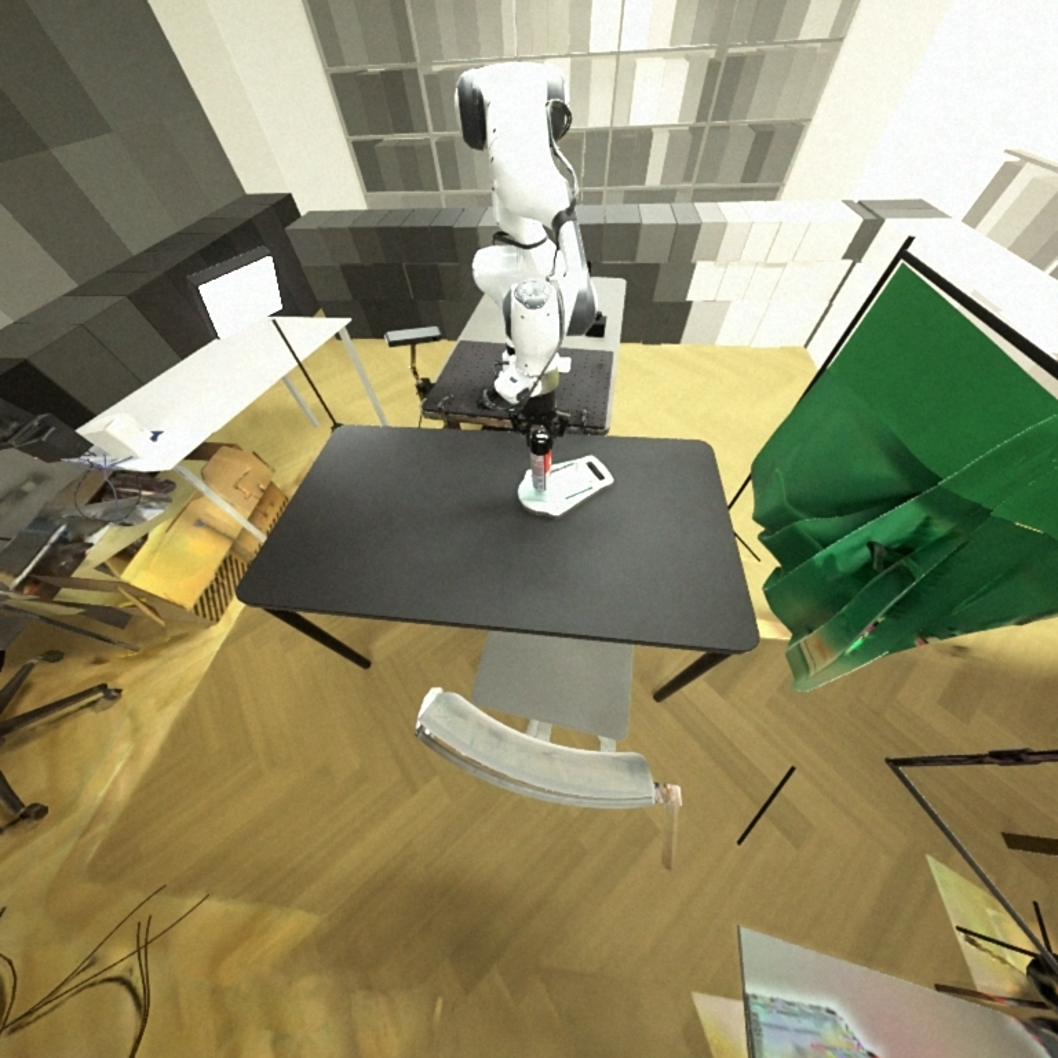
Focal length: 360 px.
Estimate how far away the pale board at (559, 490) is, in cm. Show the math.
Actual size ~ 28.5 cm
Edges: (519, 500), (612, 478)
Size in pixels = sqrt((612 - 519)**2 + (500 - 478)**2) = 96 px
Depth = focal length * actual size / size in pixels = 360 * 28.5 / 96 = 106.9 cm
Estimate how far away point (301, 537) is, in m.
1.019
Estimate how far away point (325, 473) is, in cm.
116.0
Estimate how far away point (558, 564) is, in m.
0.937
